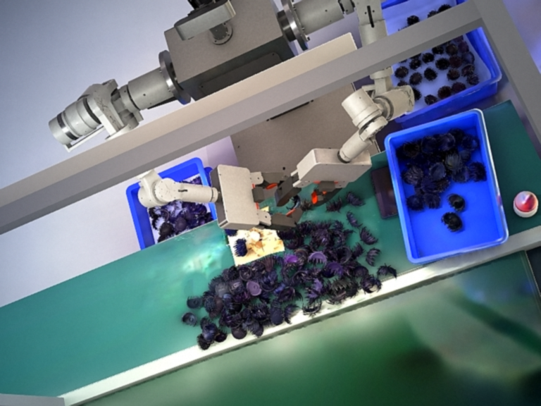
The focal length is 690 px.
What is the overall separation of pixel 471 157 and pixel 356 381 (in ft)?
2.504

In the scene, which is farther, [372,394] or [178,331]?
[178,331]

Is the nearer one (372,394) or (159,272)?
(372,394)

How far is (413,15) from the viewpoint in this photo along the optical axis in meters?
3.016

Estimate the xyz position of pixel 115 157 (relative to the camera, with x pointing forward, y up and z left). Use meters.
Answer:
(1.279, 0.084, 0.286)

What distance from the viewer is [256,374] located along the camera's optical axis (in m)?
2.177

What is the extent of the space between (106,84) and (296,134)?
846 mm

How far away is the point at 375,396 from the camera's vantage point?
204.5cm

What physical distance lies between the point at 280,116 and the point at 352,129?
0.296 metres

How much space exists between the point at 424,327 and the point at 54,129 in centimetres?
118.5

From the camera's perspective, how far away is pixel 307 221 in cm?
222.0

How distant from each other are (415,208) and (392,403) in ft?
1.897

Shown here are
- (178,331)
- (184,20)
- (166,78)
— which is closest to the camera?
(184,20)

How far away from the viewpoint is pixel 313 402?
6.879 feet

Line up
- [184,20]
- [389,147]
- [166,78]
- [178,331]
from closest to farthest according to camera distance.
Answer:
[184,20]
[166,78]
[389,147]
[178,331]

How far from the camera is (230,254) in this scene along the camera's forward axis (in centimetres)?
228.2

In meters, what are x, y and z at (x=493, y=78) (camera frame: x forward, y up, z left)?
(2.738, 0.490, -0.879)

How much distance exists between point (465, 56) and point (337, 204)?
1.071m

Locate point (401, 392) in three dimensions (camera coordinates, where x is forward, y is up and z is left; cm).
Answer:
(202.6, -55.2, -38.1)

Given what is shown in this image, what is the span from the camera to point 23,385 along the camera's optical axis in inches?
93.73

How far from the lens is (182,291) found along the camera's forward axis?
229.7cm

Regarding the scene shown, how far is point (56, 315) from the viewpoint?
2.421 metres
